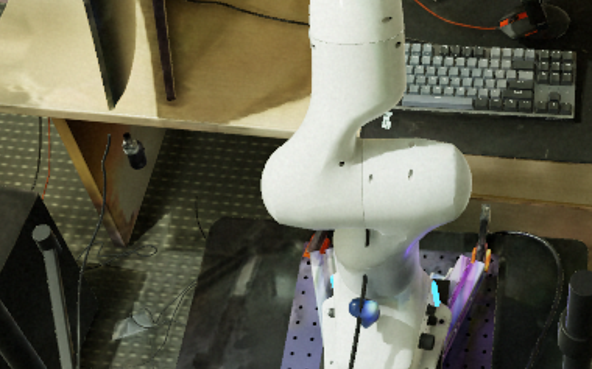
camera range to the spot at x=264, y=232 (m): 2.0
the spot at x=204, y=73 depth value (m): 2.2
closer to viewer the spot at x=178, y=13 vs the spot at x=472, y=321: spot at x=472, y=321
closer to viewer the spot at x=30, y=265 vs the spot at x=310, y=327: spot at x=310, y=327
